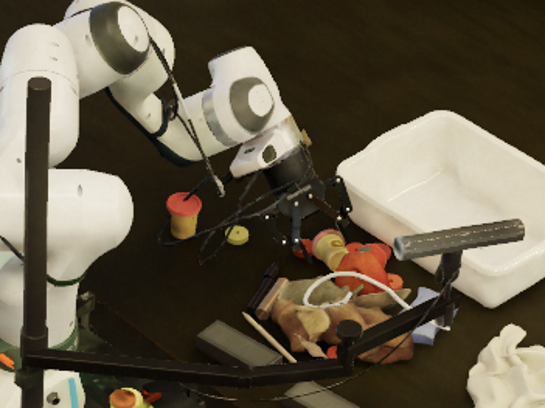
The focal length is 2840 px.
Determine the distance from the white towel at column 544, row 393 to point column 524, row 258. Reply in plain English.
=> The real-world distance between the white towel at column 544, row 393 and point column 524, row 258 is approximately 0.8 ft.
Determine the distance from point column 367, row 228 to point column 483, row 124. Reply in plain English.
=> The real-world distance between point column 367, row 228 and point column 483, row 124 is approximately 1.3 ft.
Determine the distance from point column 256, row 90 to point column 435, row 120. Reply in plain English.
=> The real-world distance between point column 256, row 90 and point column 435, row 120 is approximately 1.4 ft.
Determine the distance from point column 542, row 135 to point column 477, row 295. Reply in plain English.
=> The real-world distance between point column 542, row 135 and point column 477, row 295 is approximately 1.6 ft.
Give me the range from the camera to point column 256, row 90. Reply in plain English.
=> The image puts point column 256, row 90 at a depth of 14.1 ft.
